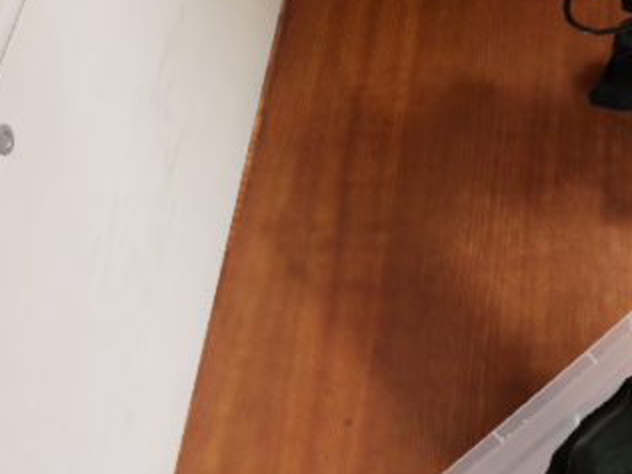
estimated 3D distance, the spot at pixel [293, 81] to the spot at pixel [477, 7] (cm)	19.2
the spot at pixel [221, 53] depth estimate (cm)	100.0
the spot at pixel [603, 119] distance to camera (cm)	98.3
the spot at pixel [395, 213] distance from lens (cm)	98.6
the spot at pixel [111, 61] depth from viewpoint (cm)	80.5
further back: the spot at pixel [543, 233] or the spot at pixel [477, 7]	spot at pixel [477, 7]
